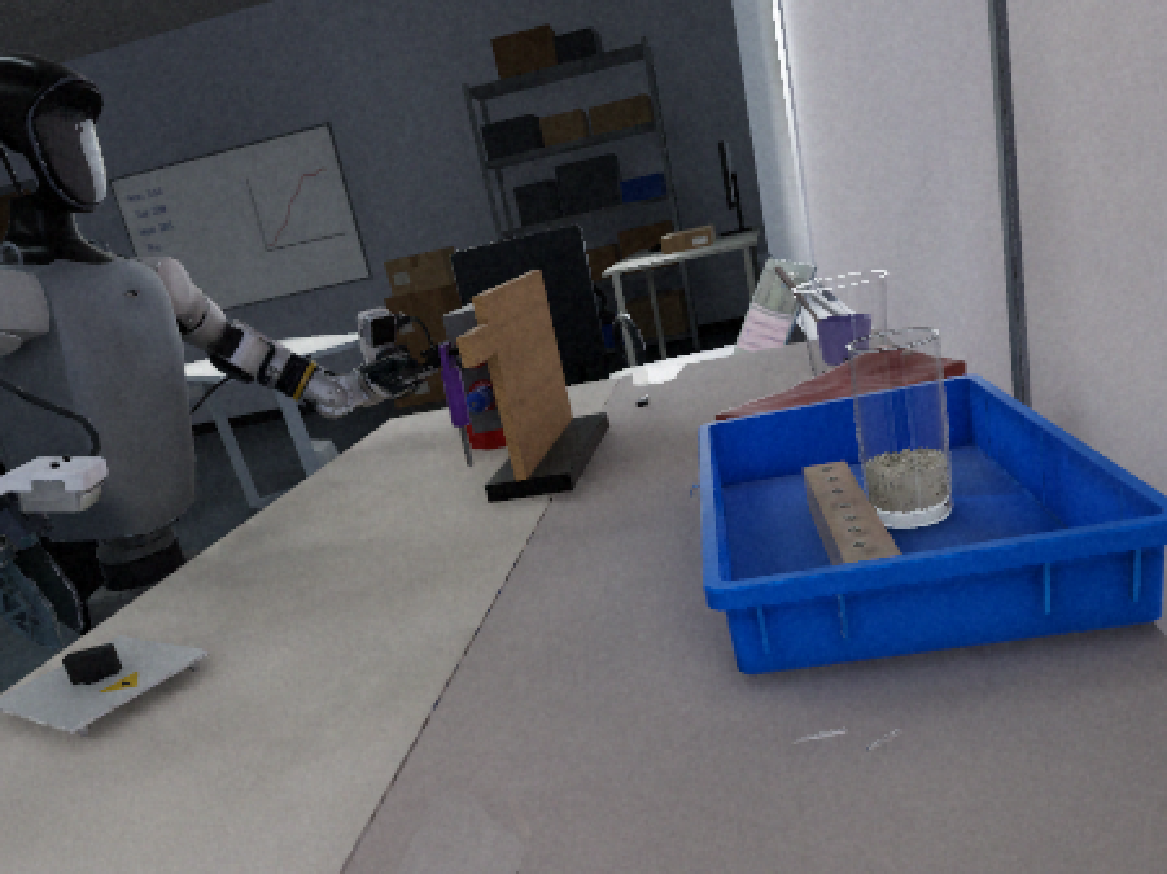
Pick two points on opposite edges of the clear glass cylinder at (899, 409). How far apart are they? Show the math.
Actual size ≈ 14.2 cm
Endpoints: (892, 329), (911, 526)
Apparent size = √((911 − 892)² + (526 − 329)²) = 198 px
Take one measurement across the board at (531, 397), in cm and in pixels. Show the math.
Actual size ≈ 22.0 cm
Endpoints: (502, 285), (556, 492)
Apparent size = √((556 − 502)² + (492 − 285)²) = 214 px
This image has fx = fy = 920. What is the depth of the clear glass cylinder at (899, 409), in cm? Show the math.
Distance = focal length × actual size / apparent size = 920 × 14.2 / 198 = 66.0 cm
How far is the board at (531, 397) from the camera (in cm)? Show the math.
Distance = focal length × actual size / apparent size = 920 × 22.0 / 214 = 94.6 cm
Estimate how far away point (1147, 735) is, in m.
0.395
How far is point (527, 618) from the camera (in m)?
0.651
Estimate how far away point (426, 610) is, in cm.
70.2
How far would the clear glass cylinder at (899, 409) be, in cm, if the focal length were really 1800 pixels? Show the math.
Distance = focal length × actual size / apparent size = 1800 × 14.2 / 198 = 129.1 cm
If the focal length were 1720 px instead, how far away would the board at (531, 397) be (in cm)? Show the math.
Distance = focal length × actual size / apparent size = 1720 × 22.0 / 214 = 176.8 cm
